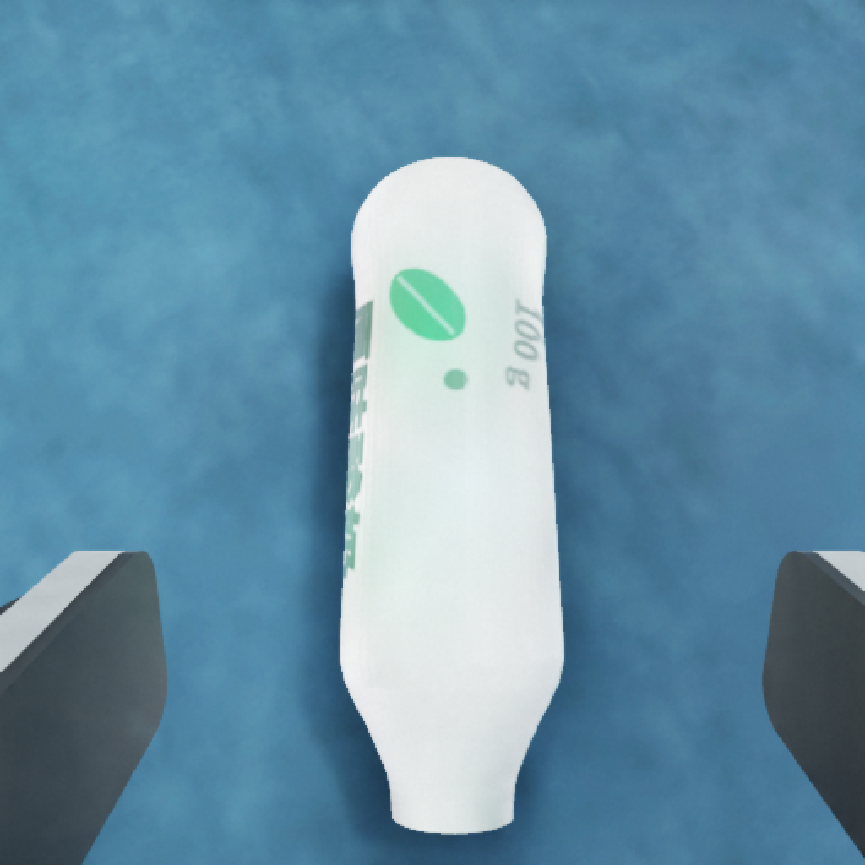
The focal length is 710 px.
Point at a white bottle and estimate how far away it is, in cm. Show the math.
Position in the image: (426, 605)
Opposite edges: (451, 157), (451, 785)
Apparent span = 785 − 157 = 628 px
Physical span ≈ 10.7 cm
Distance from the camera = focal length × physical span / apparent span = 710 × 10.7 / 628 = 12.1 cm
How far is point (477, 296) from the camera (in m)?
0.125
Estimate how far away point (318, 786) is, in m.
0.141
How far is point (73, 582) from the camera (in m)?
0.068
